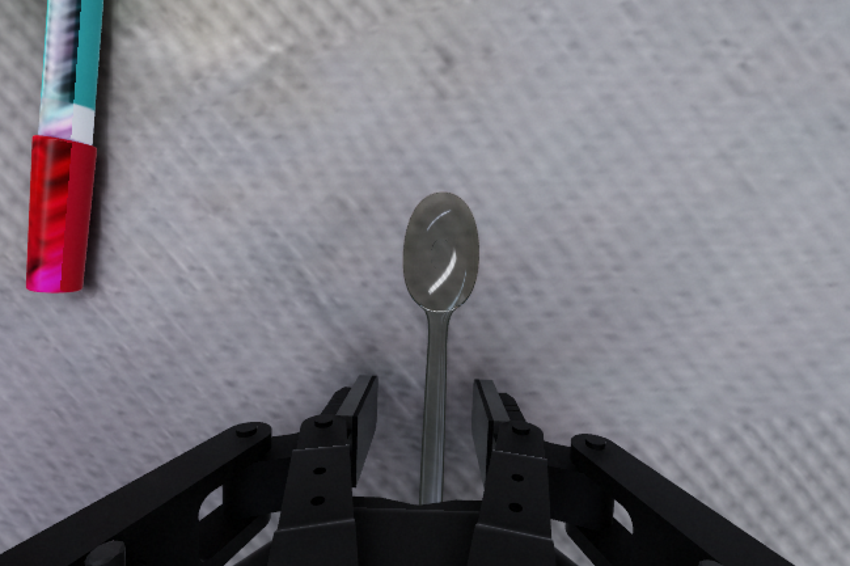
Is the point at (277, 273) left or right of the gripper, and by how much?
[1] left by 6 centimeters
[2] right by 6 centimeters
[1] left by 6 centimeters
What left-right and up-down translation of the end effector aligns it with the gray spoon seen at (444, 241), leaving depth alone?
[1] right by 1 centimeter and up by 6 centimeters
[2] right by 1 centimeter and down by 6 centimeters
[1] right by 1 centimeter and up by 6 centimeters
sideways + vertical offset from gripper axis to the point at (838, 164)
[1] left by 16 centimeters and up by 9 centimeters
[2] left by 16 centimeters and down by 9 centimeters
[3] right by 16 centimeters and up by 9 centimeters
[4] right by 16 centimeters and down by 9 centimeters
[3] right by 16 centimeters and up by 9 centimeters
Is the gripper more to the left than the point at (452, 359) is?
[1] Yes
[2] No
[1] Yes
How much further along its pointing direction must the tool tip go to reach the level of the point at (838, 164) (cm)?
1 centimeter
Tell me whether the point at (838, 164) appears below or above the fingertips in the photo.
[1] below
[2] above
[2] above
